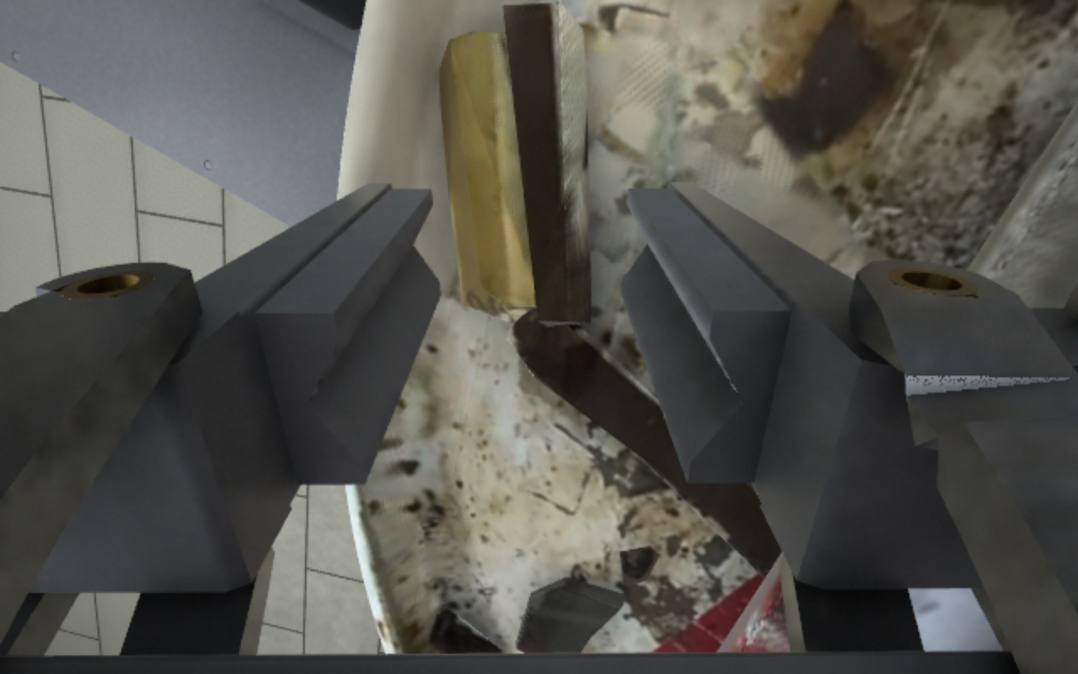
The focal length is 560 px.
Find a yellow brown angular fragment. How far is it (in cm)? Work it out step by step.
Location: (528, 176)
Opposite edges: (511, 5), (518, 319)
Span in pixels = sqrt((518 - 511)**2 + (319 - 5)**2) = 314 px
Actual span ~ 6.5 cm
Depth = focal length * actual span / span in pixels = 560 * 6.5 / 314 = 11.6 cm
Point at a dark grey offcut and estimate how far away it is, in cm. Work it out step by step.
Location: (556, 631)
Opposite edges: (525, 609), (597, 630)
Span in pixels = sqrt((597 - 525)**2 + (630 - 609)**2) = 75 px
Actual span ~ 2.1 cm
Depth = focal length * actual span / span in pixels = 560 * 2.1 / 75 = 15.7 cm
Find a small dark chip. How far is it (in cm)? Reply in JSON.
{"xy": [645, 560], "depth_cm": 15.1}
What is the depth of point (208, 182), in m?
1.062
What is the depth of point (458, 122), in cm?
12.1
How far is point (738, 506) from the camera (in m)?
0.140
